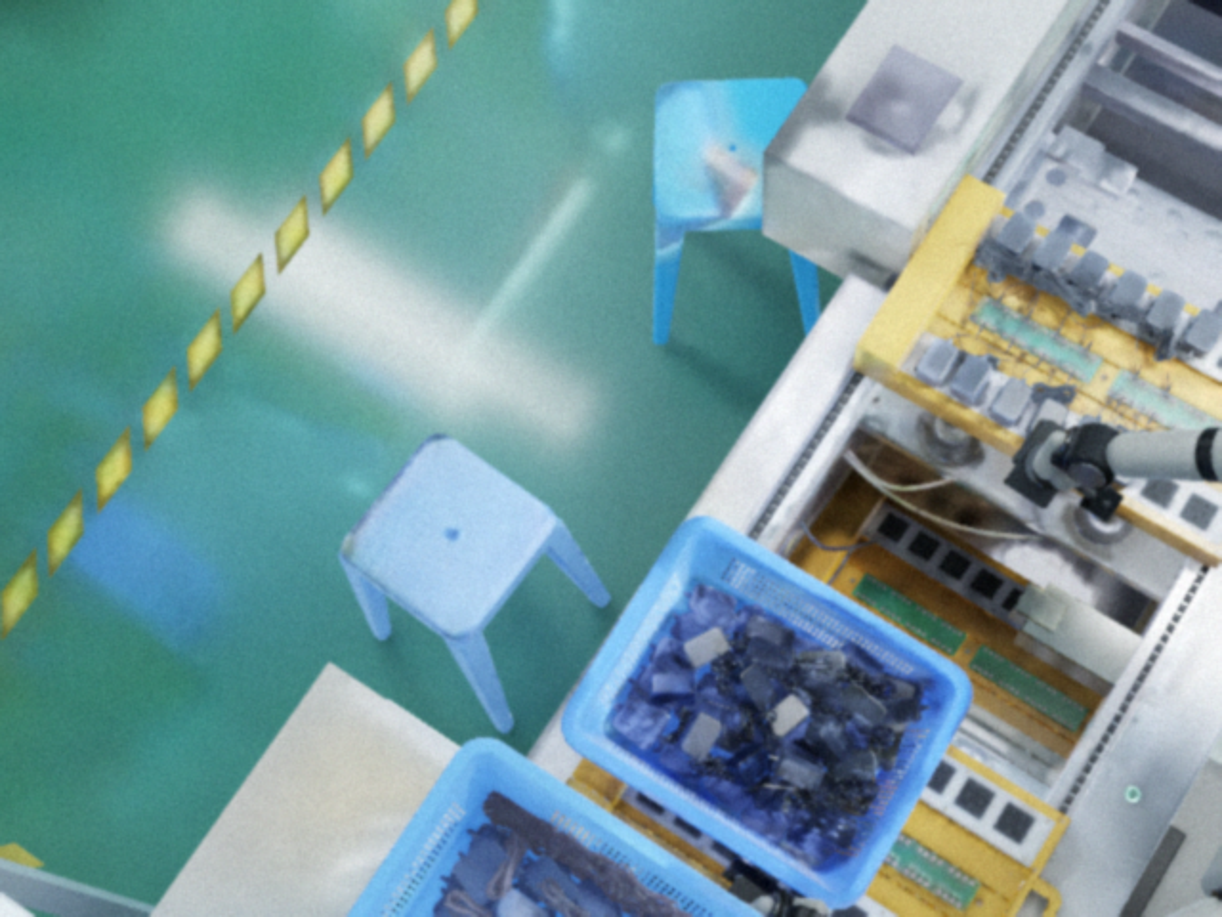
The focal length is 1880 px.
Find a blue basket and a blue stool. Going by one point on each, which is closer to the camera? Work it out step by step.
Blue basket: at (709, 635), depth ~ 237.7 cm
Blue stool: at (443, 575), depth ~ 284.7 cm
Compare the depths: 237.7 < 284.7
Answer: blue basket
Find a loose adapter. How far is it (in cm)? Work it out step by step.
Position in the image: (701, 736)
Opposite edges: (685, 758), (714, 716)
Span in the image = sqrt((714 - 685)**2 + (758 - 716)**2) = 51 px
Physical span ~ 6.4 cm
Depth = focal length * physical span / span in the image = 1880 * 6.4 / 51 = 235.9 cm
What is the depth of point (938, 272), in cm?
259.1
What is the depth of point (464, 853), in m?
2.118
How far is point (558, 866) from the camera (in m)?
2.083
